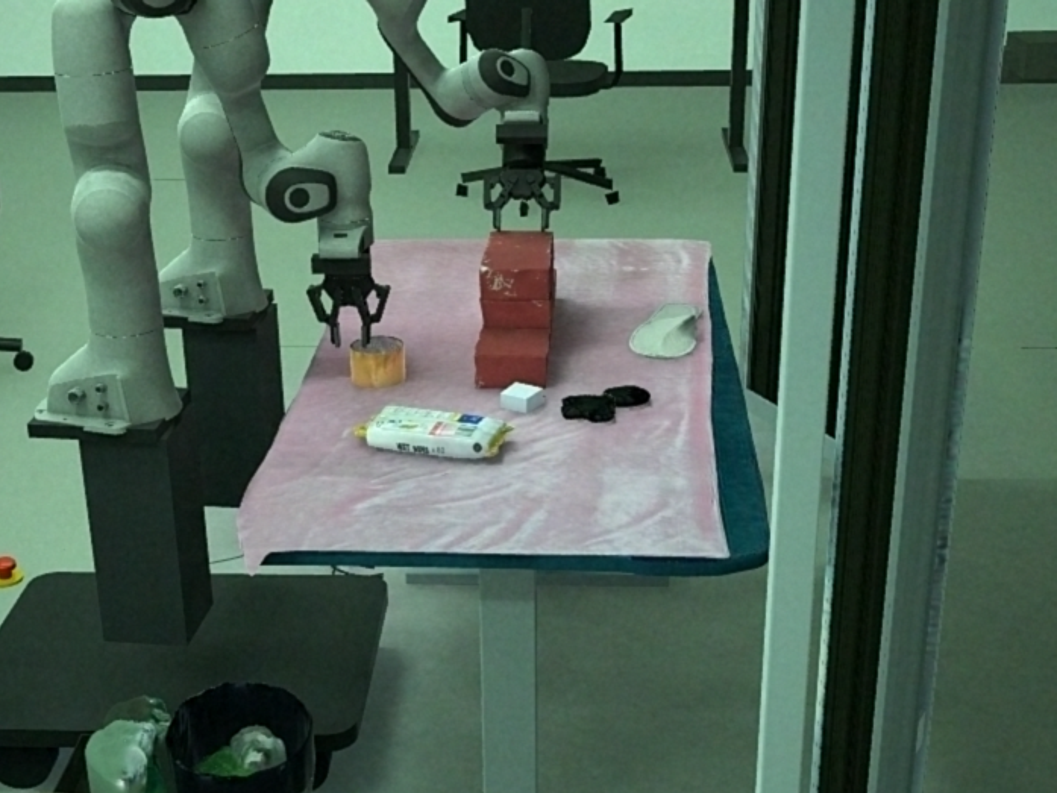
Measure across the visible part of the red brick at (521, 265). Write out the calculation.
Real size ≈ 12.0 cm
Edges: (480, 265), (553, 265)
Apparent size = 553 - 480 = 73 px
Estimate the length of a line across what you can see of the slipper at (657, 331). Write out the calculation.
Real size ≈ 10.9 cm
Edges: (634, 331), (697, 331)
Apparent size = 697 - 634 = 63 px
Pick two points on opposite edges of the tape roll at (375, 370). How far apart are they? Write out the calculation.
Real size ≈ 8.8 cm
Edges: (350, 361), (404, 361)
Apparent size = 404 - 350 = 54 px
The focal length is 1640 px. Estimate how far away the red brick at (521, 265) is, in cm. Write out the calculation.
Depth = focal length × real size / apparent size = 1640 × 12.0 / 73 = 269.6 cm
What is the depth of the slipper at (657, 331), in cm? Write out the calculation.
Depth = focal length × real size / apparent size = 1640 × 10.9 / 63 = 283.7 cm
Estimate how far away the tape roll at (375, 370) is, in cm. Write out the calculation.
Depth = focal length × real size / apparent size = 1640 × 8.8 / 54 = 267.3 cm
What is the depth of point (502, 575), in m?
2.29
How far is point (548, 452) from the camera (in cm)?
240.4
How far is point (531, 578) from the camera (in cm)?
228.8
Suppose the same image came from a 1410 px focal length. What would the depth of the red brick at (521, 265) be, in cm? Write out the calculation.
Depth = focal length × real size / apparent size = 1410 × 12.0 / 73 = 231.8 cm
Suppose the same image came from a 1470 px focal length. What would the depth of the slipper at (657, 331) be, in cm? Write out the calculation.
Depth = focal length × real size / apparent size = 1470 × 10.9 / 63 = 254.3 cm
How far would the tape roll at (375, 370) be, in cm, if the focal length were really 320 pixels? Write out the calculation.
Depth = focal length × real size / apparent size = 320 × 8.8 / 54 = 52.1 cm
